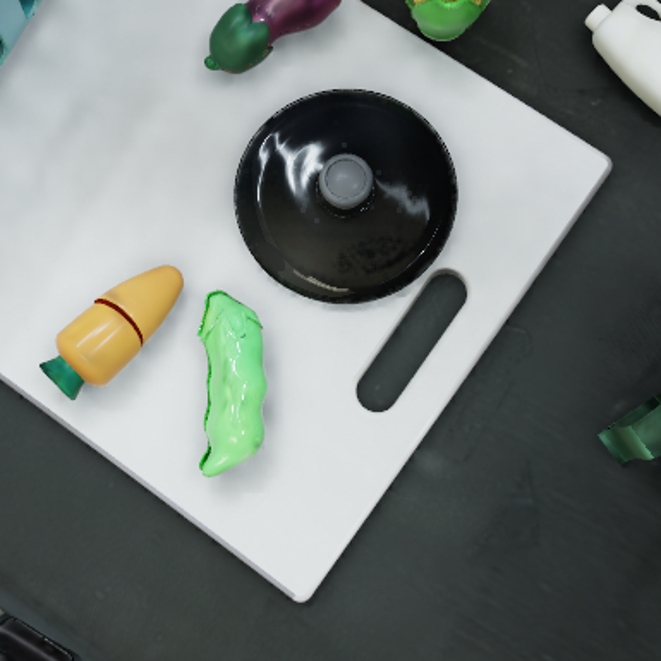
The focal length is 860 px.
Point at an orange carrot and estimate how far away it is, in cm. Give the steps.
Pixel: (84, 340)
Opposite edges: (55, 383), (126, 319)
Size in pixels = √((126 − 55)² + (383 − 319)²) = 96 px
Real size ≈ 4.6 cm
Depth = focal length × real size ÷ size in pixels = 860 × 4.6 ÷ 96 = 41.2 cm
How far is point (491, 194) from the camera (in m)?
0.449
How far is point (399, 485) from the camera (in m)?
0.435
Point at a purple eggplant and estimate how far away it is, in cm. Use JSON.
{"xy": [266, 11], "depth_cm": 44.0}
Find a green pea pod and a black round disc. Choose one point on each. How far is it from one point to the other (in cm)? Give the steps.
Green pea pod: pixel (232, 426), depth ≈ 40.3 cm
Black round disc: pixel (380, 179), depth ≈ 44.1 cm
Offset across the image ≈ 14.3 cm
Depth offset = 44.1 − 40.3 = 3.8 cm
Distance = √(offset across the image² + depth offset²) = √(14.3² + 3.8²) = 14.8 cm
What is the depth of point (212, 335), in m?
0.419
